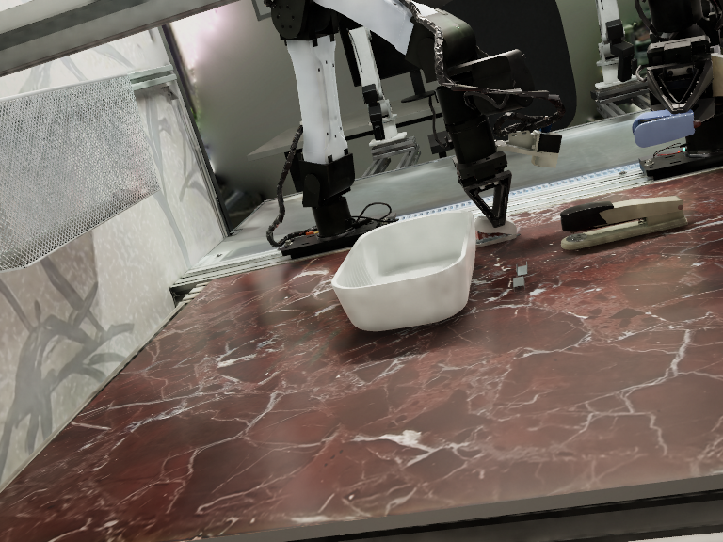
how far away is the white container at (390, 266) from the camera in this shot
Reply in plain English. Looking through the camera, the white container at (390, 266) is about 40.5 inches away.
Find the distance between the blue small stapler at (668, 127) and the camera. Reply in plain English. The camera sees the blue small stapler at (668, 127) at a depth of 29.6 inches.
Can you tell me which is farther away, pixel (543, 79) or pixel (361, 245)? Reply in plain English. Comparing pixel (361, 245) and pixel (543, 79), the more distant object is pixel (543, 79).
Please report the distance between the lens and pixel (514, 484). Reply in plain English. Pixel (514, 484) lies at roughly 20.3 inches from the camera.
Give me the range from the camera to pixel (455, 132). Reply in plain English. From the lens, pixel (455, 132) is about 38.1 inches away.
